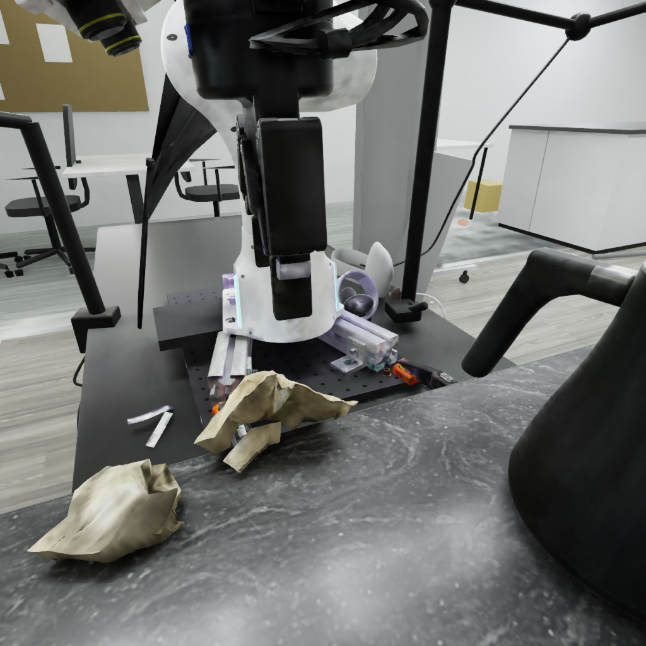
> Find the real distance, not the image one, between the crumpled paper @ (257, 397) and pixel (635, 460).
About 20.5 centimetres apart.
> Find the real distance, not the image one, between pixel (430, 103) and pixel (55, 440).
About 165.9 centimetres apart.
> Find the real distance, not the image one, between pixel (339, 570) and pixel (98, 506).
About 13.6 centimetres apart.
> Find the real distance, not the image one, between pixel (539, 491) and pixel (342, 447).
About 13.3 centimetres apart.
> What is the depth value of the crumpled paper @ (257, 397)?
28.4 centimetres, roughly.
> Work out how far pixel (342, 447) is from the camera's viewpoint.
Somewhere near 32.2 centimetres.
